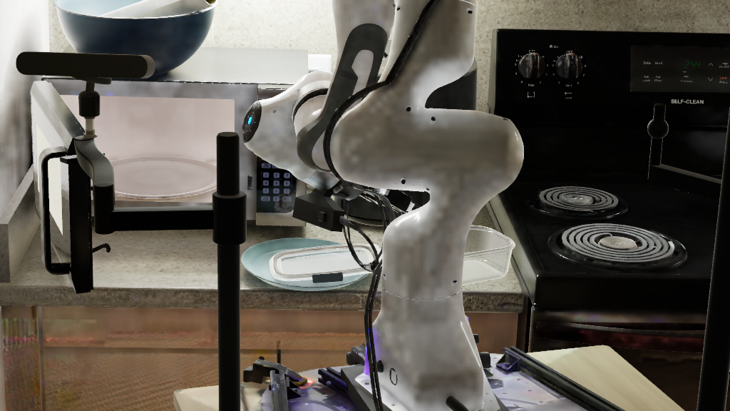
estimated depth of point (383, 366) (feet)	7
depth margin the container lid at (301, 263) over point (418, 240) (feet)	2
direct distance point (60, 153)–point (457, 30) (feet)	2
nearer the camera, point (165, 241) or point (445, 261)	point (445, 261)
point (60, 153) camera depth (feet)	7
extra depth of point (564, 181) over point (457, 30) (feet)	3
